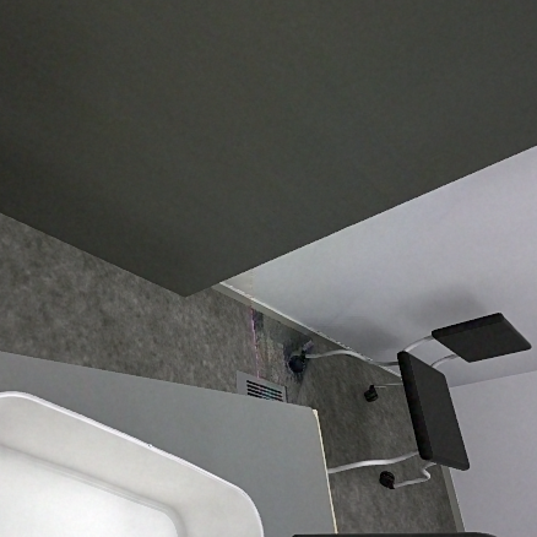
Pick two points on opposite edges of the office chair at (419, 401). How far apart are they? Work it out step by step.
Actual size ≈ 46.3 cm
Opposite edges: (407, 345), (433, 464)
Size in the image = sqrt((433 - 407)^2 + (464 - 345)^2) = 122 px
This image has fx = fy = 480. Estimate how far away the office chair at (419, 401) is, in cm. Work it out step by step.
Distance = focal length * actual size / size in the image = 480 * 46.3 / 122 = 182.2 cm
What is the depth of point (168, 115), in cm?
104.0
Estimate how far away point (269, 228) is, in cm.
140.9
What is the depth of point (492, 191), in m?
1.444
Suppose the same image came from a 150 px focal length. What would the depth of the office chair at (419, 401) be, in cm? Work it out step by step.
Distance = focal length * actual size / size in the image = 150 * 46.3 / 122 = 56.9 cm
